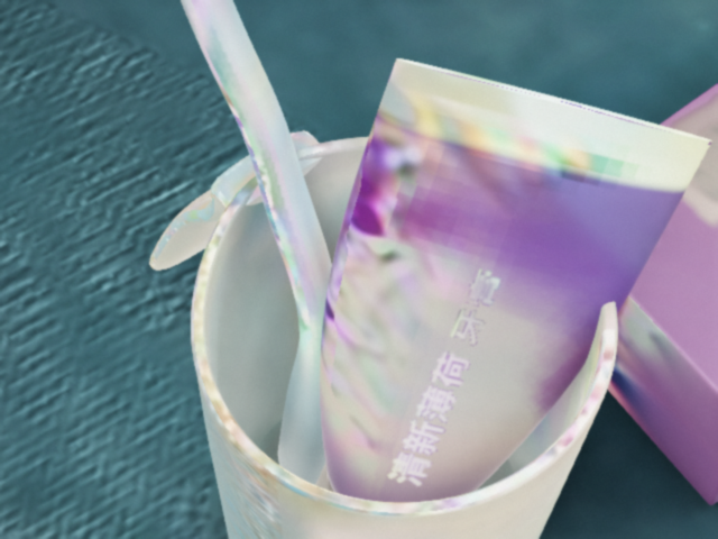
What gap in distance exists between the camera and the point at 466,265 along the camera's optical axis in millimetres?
474

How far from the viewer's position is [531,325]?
1.583 feet

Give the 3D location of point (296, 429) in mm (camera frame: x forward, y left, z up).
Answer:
(532, 13, -34)

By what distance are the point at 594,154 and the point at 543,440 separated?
3.87 inches

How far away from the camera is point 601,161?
46.0 cm

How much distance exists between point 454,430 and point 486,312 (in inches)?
1.27

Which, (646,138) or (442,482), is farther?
(442,482)

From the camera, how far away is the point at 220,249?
48.6 centimetres

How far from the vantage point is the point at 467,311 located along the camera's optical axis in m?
0.481

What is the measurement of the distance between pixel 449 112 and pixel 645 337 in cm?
11.4

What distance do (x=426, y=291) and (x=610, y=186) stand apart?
42 millimetres

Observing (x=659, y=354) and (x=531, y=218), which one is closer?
(x=531, y=218)

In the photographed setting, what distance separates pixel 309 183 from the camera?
50.3 centimetres

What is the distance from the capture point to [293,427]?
53.4 cm

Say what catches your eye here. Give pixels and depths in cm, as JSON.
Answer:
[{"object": "purple tube", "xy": [444, 247], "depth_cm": 47.2}]

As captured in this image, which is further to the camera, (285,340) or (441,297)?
(285,340)

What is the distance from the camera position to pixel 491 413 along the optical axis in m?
0.499

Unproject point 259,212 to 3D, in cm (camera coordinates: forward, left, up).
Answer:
(49.8, 2.0, 1.1)
